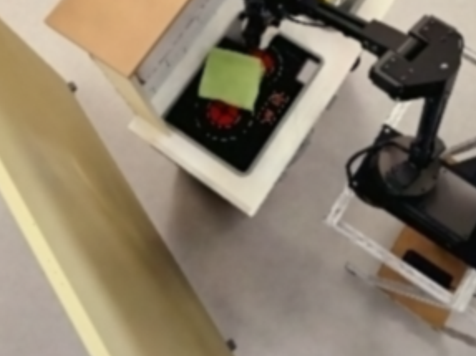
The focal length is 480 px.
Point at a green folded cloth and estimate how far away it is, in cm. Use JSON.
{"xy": [228, 76], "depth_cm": 90.8}
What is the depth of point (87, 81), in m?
1.63
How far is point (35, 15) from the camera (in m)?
1.68
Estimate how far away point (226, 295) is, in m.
1.47
